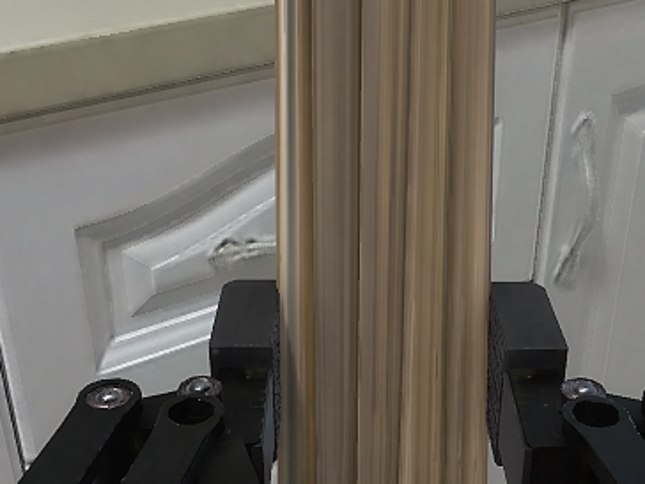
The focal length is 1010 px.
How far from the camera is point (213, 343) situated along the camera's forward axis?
0.411 ft

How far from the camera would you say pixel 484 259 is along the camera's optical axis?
13.5cm

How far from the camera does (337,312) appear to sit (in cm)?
13.6

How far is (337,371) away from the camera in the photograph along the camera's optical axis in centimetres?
13.8

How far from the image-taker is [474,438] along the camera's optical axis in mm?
139

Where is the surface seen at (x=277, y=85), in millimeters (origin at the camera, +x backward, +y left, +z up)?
(-133, 6, 20)

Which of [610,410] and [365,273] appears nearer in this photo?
[610,410]

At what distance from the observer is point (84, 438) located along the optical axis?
4.24 inches

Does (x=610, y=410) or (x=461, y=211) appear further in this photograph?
(x=461, y=211)

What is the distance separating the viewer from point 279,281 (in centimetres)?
13.8

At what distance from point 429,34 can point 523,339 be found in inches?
1.59

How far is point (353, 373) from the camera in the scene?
0.138 metres

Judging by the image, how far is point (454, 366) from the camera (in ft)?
0.451

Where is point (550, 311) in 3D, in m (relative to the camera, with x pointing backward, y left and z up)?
(-0.132, -0.030, -0.009)

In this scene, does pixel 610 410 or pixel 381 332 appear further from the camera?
pixel 381 332

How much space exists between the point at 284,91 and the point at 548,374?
0.162 ft

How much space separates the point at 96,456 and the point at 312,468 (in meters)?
0.043

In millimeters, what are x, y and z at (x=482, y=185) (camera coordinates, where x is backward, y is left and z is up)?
(-133, -21, 7)

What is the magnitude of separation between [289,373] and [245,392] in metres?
0.019

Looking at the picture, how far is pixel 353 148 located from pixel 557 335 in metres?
0.035

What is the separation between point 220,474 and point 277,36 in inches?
2.26
